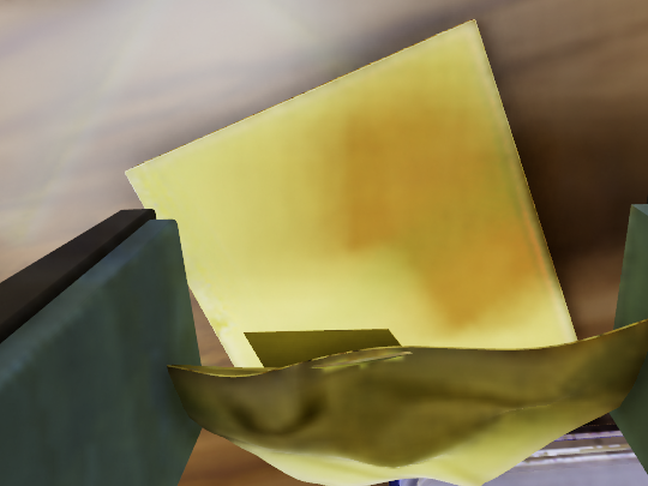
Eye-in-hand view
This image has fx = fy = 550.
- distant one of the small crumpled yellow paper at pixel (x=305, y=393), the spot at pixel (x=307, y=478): The spot at pixel (x=307, y=478).
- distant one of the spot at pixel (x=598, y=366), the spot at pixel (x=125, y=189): The spot at pixel (x=125, y=189).
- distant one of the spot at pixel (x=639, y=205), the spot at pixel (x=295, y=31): The spot at pixel (x=295, y=31).
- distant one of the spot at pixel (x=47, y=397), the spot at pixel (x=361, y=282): The spot at pixel (x=361, y=282).
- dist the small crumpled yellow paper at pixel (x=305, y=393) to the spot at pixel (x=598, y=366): 3.2 centimetres.
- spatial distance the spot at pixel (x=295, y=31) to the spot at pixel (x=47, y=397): 8.9 centimetres.
